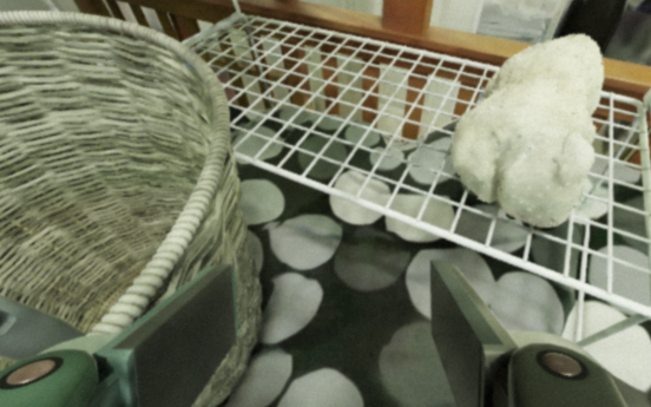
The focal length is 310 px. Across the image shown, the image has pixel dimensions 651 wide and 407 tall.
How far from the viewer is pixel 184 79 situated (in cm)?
21.1

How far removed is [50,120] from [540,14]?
1.555 meters

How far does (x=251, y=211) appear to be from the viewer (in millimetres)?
450

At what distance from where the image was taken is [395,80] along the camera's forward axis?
1468mm

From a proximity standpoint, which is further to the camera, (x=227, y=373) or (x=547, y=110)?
(x=227, y=373)

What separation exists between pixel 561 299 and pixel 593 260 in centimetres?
9.4

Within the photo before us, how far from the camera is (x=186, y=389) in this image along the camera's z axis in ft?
0.225

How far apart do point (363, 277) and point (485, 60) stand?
381mm

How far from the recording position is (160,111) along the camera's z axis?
254mm

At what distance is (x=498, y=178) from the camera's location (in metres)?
0.214

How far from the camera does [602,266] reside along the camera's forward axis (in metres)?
0.362

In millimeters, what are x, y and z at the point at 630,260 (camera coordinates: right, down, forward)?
(390, 72, 355)

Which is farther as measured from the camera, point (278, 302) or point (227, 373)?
point (278, 302)

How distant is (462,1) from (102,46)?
1.258m

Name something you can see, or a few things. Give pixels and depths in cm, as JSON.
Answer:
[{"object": "woven wicker basket", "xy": [178, 168], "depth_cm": 30.4}, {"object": "white stuffed animal", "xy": [532, 90], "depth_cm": 20.0}, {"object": "white wire rack", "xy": [650, 216], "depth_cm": 21.5}]

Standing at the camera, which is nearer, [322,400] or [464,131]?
[464,131]

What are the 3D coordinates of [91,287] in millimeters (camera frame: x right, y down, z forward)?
(-247, 89, 384)

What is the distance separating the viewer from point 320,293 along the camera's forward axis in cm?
36.7
